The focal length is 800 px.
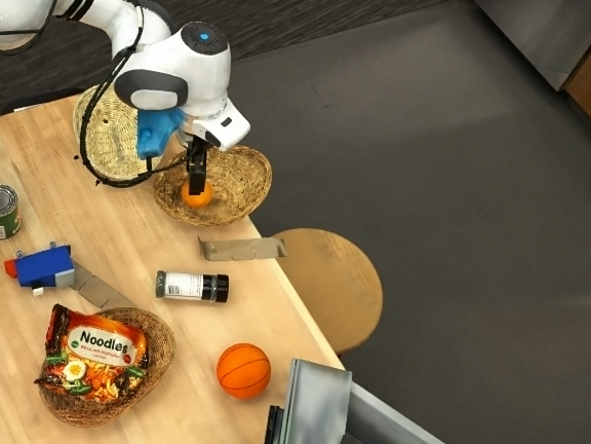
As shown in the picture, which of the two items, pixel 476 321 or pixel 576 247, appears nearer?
pixel 476 321

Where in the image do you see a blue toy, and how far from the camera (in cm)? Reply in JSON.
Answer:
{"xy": [47, 273], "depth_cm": 131.4}

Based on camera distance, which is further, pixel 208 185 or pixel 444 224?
pixel 444 224

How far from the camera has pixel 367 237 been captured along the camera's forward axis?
2.804m

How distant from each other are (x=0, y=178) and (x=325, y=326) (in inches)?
30.22

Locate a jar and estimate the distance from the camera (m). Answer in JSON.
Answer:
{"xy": [175, 284], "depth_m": 1.359}

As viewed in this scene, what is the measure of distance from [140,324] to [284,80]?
1.967 m

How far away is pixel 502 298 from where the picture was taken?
109.54 inches

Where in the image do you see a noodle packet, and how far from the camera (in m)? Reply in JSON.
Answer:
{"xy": [90, 370], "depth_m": 1.217}

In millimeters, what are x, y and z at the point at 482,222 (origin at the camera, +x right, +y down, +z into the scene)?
(684, 2, 2950)

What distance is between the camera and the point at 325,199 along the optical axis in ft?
9.371

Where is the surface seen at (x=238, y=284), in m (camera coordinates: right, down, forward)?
(-0.103, 0.112, 1.438)

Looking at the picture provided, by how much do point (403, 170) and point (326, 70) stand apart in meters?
0.539

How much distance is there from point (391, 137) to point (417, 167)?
159 millimetres

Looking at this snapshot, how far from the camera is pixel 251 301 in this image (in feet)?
4.670

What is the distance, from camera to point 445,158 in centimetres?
308.5

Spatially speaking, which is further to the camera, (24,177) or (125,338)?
(24,177)

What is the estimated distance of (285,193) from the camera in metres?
2.834

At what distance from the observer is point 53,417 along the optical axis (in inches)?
48.62

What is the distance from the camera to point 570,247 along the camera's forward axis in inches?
117.07
